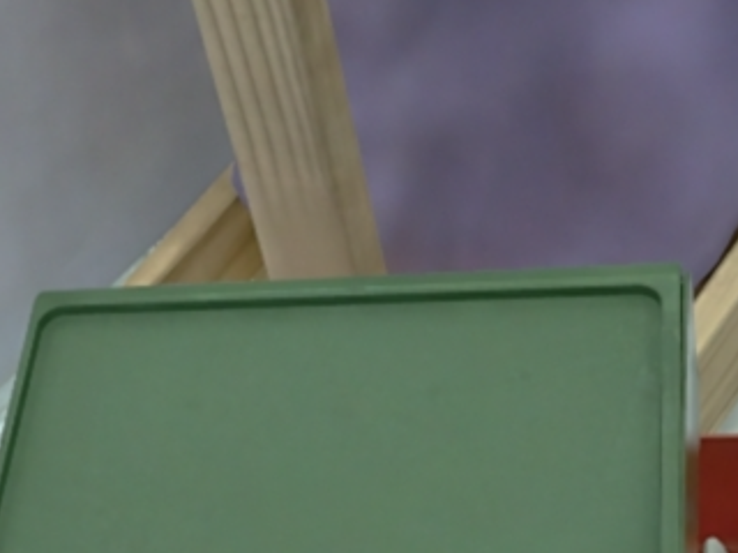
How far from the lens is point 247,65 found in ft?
2.477

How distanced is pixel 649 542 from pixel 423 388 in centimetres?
8.6

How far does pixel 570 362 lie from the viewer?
0.649 m

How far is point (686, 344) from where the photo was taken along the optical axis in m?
0.643

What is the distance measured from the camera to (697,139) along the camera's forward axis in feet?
2.913

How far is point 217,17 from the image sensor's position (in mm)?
746

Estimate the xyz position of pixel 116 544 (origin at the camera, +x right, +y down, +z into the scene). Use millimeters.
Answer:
(-72, 77, 628)

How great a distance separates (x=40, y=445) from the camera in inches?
25.89

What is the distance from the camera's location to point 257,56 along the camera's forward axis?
2.454ft

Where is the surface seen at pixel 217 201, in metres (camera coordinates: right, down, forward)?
(-0.065, -0.032, 0.957)

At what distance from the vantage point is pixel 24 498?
2.115 feet

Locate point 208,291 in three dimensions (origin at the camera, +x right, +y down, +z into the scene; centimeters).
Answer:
(-4.9, 0.5, 68.4)

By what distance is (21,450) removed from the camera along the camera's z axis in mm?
657
